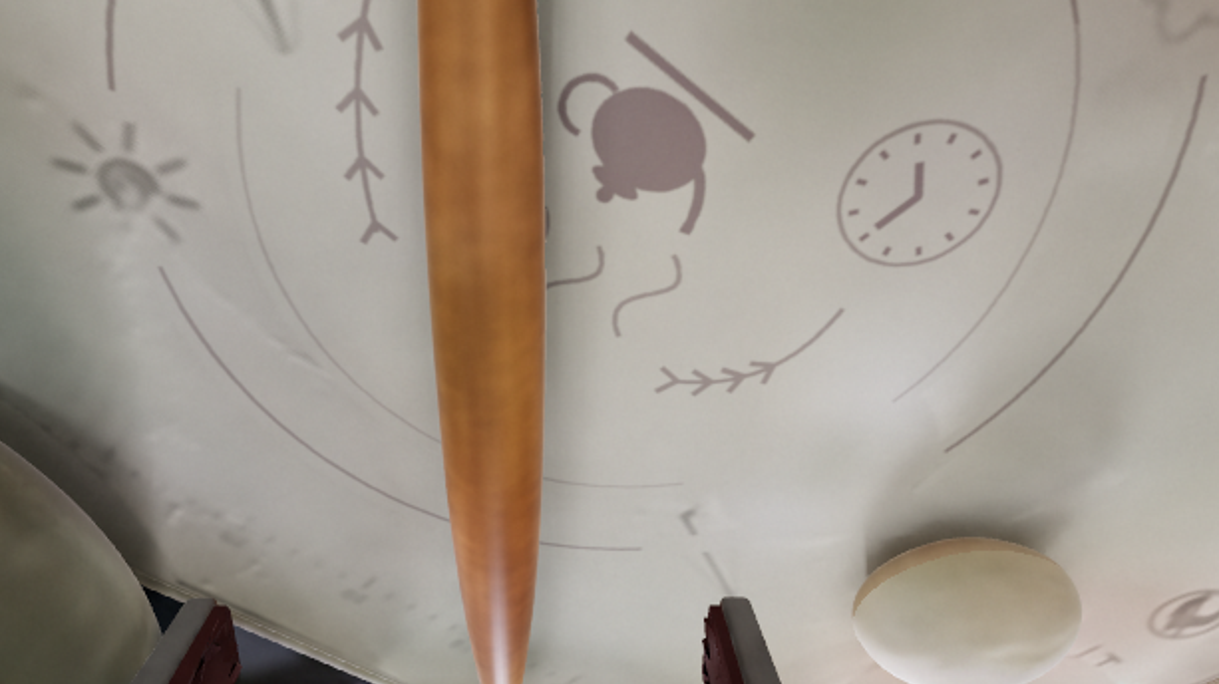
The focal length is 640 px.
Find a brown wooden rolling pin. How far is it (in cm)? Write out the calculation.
Position in the image: (486, 239)
Endpoints: (421, 177), (544, 173)
Size in the image = sqrt((544 - 421)^2 + (177 - 173)^2) = 123 px
Actual size ≈ 2.6 cm
Distance from the camera = focal length * actual size / size in the image = 640 * 2.6 / 123 = 13.5 cm
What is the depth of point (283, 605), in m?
0.24
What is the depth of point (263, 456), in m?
0.20
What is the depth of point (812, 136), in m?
0.15
